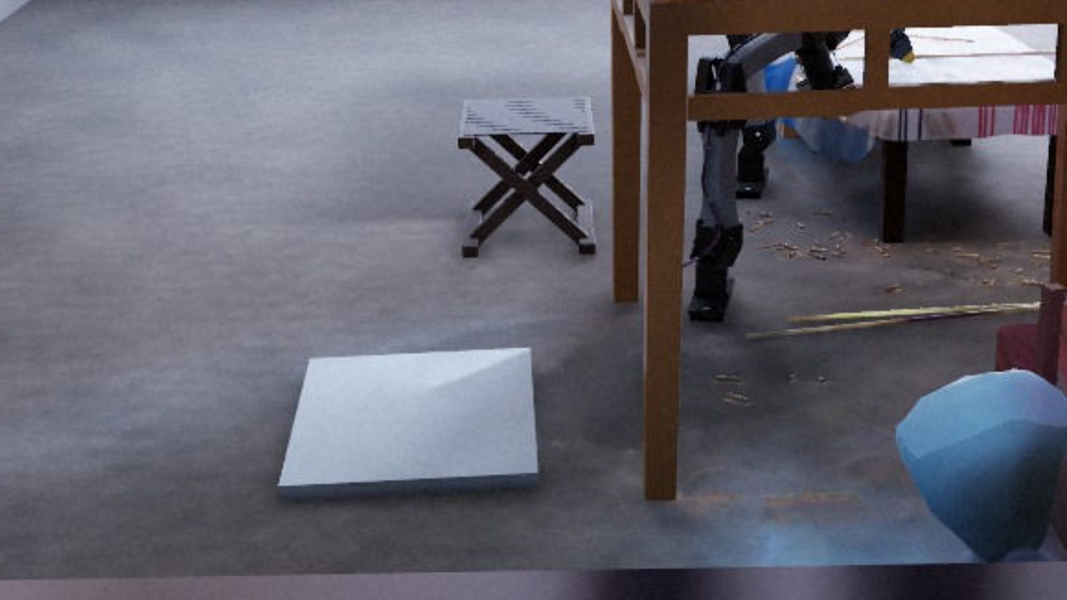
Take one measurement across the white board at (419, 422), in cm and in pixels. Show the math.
Physical size ~ 40.0 cm
Opposite edges: (292, 429), (535, 416)
Apparent size = sqrt((535 - 292)**2 + (429 - 416)**2) = 243 px
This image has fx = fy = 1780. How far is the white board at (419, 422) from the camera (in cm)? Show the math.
Distance from the camera = focal length * physical size / apparent size = 1780 * 40.0 / 243 = 293.0 cm
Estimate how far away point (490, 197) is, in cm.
401.4
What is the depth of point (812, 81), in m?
3.52
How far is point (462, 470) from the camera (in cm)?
276.0
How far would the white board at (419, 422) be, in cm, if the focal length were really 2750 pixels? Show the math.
Distance from the camera = focal length * physical size / apparent size = 2750 * 40.0 / 243 = 452.7 cm
